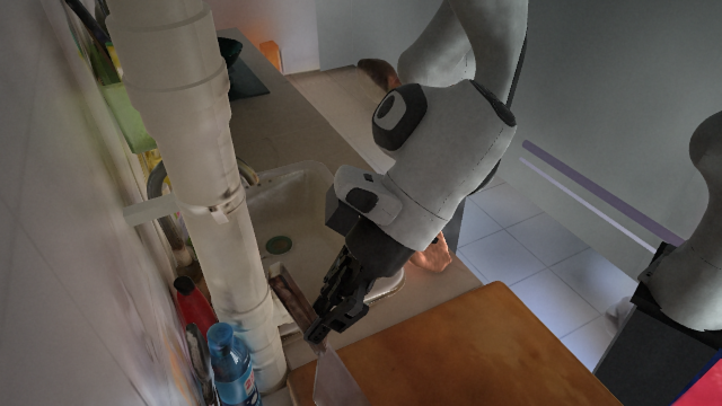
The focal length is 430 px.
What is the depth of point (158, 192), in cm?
69.0
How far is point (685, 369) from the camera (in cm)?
85.1
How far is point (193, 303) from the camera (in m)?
0.645
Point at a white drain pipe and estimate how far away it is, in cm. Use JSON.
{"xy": [163, 41], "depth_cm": 34.8}
